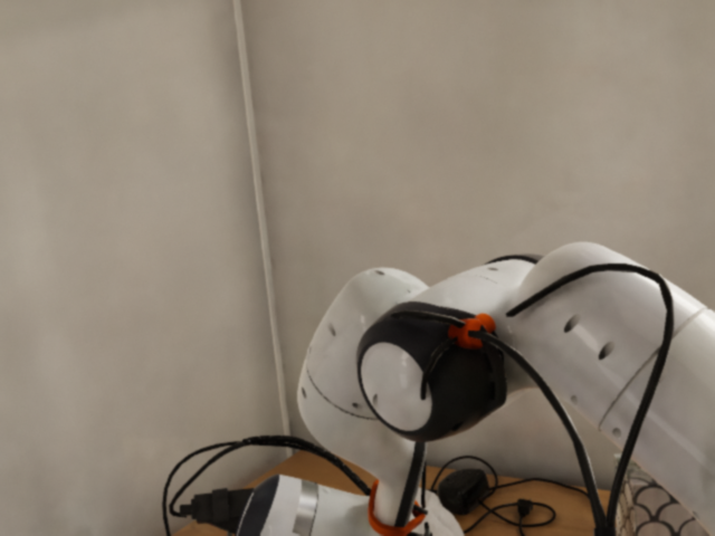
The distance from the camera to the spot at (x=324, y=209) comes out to 5 feet.
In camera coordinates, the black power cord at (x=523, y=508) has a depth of 4 feet.
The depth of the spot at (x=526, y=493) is 5 feet.
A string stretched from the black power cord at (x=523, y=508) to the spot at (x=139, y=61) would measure 3 feet.
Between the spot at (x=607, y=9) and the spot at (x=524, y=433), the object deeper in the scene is the spot at (x=524, y=433).
